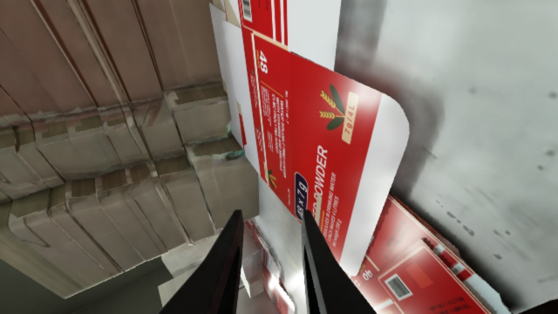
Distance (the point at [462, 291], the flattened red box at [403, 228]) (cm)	4.8
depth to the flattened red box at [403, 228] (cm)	18.6
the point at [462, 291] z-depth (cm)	15.6
